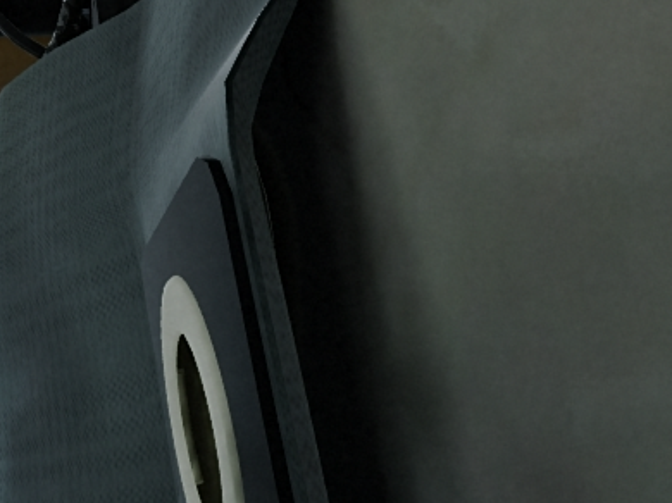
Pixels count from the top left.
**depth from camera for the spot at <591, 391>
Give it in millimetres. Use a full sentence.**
The depth of the spot at <591, 391> is 69 mm.

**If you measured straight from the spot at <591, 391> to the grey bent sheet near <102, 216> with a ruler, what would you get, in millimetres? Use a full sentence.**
distance from the spot at <591, 391> to the grey bent sheet near <102, 216> is roughly 164 mm

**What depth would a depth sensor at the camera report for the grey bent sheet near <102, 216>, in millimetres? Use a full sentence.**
The camera's distance to the grey bent sheet near <102, 216> comes out to 200 mm.

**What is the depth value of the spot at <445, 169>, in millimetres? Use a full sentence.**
The spot at <445, 169> has a depth from the camera of 87 mm.

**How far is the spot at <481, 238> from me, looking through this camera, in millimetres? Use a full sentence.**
The spot at <481, 238> lies at roughly 81 mm from the camera.

